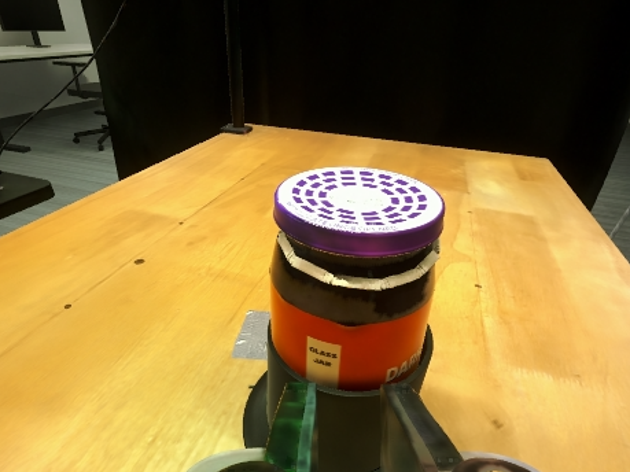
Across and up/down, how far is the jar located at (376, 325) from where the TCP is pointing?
Right: 1.4 centimetres, up: 1.5 centimetres.
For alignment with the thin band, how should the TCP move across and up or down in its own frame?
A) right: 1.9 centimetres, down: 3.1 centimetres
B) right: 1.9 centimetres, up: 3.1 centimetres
B) right: 1.9 centimetres, up: 3.1 centimetres
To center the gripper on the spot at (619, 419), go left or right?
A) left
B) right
B) right
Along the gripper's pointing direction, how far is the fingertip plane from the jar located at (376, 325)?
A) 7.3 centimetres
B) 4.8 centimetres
B) 4.8 centimetres
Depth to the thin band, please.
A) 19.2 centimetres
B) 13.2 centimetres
B) 13.2 centimetres
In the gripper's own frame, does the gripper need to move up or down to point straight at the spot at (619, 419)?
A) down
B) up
A) down
